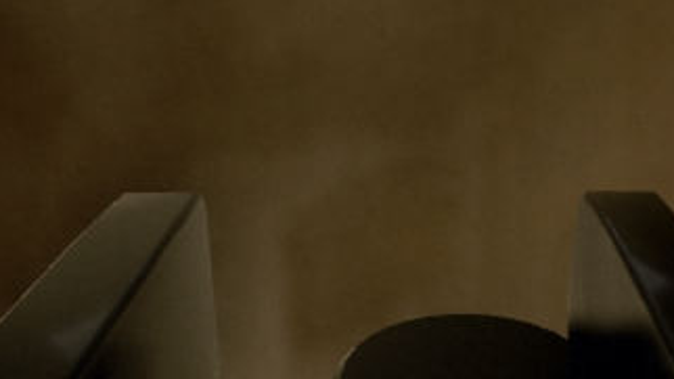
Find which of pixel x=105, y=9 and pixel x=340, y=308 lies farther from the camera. pixel x=340, y=308
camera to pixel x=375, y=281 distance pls 13.4 cm
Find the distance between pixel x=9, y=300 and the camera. 9.6 cm
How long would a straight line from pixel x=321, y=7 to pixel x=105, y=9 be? 3.0 cm
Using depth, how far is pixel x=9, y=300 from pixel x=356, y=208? 5.0 cm
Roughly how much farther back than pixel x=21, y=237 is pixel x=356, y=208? 3.3 cm
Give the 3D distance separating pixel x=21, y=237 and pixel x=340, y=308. 5.0 cm
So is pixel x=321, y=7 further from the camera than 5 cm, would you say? yes
